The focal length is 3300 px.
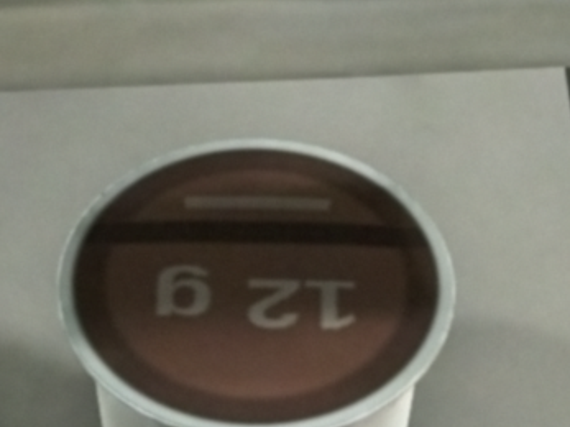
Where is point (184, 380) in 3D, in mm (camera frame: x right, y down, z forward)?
(-12, 20, 390)

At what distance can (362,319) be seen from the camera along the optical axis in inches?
15.62

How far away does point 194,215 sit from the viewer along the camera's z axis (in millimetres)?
407

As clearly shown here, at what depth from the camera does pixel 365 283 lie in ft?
1.314

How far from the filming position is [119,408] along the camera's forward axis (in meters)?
0.400

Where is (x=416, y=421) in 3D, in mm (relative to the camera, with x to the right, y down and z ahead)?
(18, 28, 446)

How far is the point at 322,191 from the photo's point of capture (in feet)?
1.348

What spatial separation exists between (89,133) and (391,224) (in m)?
0.085

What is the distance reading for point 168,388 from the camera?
1.279 ft

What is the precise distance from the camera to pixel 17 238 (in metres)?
0.467

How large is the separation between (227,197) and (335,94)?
80 millimetres

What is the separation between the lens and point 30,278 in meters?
0.462

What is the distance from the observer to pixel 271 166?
41.4 centimetres

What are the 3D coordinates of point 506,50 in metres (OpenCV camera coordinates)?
(0.013, -0.010, 0.199)
